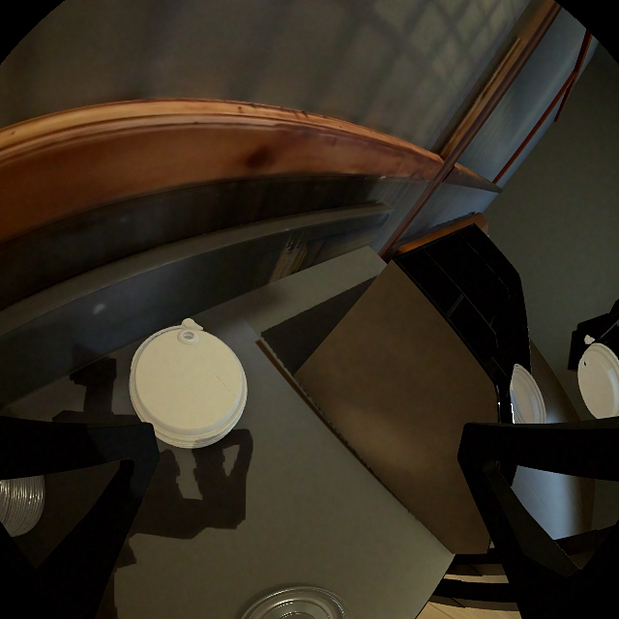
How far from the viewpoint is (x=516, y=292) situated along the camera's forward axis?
0.928 feet

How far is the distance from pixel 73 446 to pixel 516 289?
0.41 meters

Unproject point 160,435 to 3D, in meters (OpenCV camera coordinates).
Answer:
(-0.102, 0.086, 0.152)

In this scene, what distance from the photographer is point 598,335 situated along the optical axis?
17.7cm

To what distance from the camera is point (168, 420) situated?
0.15 meters

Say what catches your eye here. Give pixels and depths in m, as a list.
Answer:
- black organizer [427,364]: 0.146 m

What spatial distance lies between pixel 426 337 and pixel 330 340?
0.07 metres

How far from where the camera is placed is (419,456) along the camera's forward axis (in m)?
0.17

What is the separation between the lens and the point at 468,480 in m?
0.06

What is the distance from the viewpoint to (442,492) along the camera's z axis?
166 millimetres

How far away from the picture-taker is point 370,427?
19.9cm

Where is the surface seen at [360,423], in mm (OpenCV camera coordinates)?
(41, 93, 206)

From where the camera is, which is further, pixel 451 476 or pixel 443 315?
pixel 451 476

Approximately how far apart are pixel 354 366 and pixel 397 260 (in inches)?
3.31

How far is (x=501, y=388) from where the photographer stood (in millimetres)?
214

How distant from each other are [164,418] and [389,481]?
0.20 metres

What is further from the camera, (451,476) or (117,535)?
(451,476)

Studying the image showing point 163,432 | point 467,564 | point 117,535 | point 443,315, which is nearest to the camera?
point 117,535
